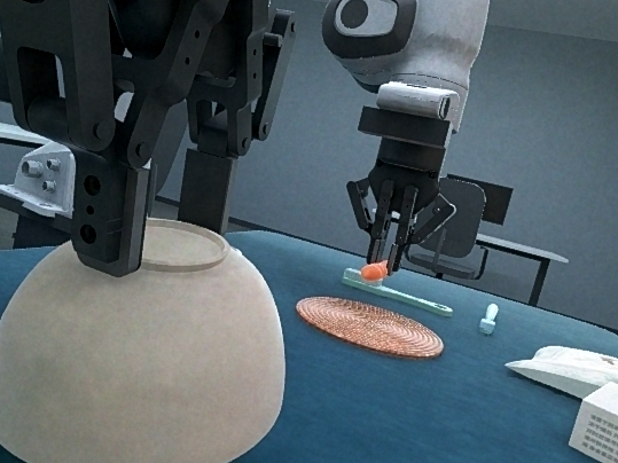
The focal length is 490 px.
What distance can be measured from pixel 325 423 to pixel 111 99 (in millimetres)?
236

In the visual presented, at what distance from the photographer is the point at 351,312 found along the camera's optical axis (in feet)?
1.824

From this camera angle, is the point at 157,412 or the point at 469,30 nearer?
the point at 157,412

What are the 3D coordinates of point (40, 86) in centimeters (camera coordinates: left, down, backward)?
(7.3, -4.0, -13.4)

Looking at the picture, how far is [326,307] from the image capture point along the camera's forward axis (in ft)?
1.796

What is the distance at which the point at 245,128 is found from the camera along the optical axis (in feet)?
0.685

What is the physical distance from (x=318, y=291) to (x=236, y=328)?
47.0cm

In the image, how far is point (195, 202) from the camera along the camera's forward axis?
21.7 cm

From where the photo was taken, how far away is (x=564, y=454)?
34.3 centimetres

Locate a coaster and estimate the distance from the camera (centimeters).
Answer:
(377,322), 53.8 centimeters

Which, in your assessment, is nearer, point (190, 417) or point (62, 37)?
point (62, 37)

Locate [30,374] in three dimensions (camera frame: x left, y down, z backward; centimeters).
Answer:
(8.9, 4.5, -15.7)

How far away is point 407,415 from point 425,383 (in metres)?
0.075

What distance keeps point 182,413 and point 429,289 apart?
29.72 inches

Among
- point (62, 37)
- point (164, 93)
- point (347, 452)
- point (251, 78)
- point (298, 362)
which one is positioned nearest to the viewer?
point (62, 37)

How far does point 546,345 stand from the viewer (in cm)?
66.1

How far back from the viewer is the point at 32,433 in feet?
0.509

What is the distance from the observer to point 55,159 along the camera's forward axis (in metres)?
0.662
